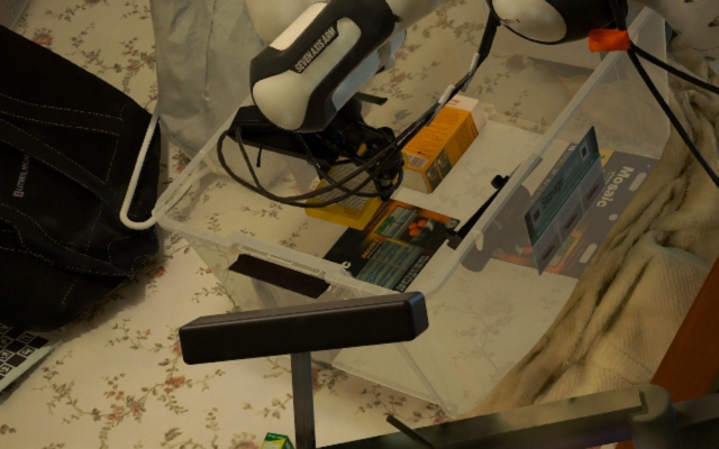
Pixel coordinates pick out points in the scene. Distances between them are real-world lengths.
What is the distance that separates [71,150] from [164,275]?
215mm

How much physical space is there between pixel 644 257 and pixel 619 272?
3.7 cm

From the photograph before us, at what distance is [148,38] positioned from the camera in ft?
9.028

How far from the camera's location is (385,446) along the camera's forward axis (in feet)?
4.365

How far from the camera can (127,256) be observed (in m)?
2.355

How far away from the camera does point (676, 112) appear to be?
2277mm

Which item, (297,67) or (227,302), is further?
(227,302)

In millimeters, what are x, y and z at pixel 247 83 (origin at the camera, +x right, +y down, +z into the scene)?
(-139, -175, 2374)

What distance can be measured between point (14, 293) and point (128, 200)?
204mm

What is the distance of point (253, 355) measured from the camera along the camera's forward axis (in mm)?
1304

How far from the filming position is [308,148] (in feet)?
6.607

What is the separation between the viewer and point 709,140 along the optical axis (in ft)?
7.342

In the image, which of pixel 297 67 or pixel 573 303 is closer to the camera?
pixel 297 67

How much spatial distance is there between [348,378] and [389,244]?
0.195 meters

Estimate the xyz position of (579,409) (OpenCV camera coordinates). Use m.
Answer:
(0.151, 0.127, 1.313)

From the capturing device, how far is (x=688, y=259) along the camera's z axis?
6.948ft

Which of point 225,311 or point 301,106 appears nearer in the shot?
point 301,106

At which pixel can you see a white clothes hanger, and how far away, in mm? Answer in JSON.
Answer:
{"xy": [125, 208], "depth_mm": 2403}
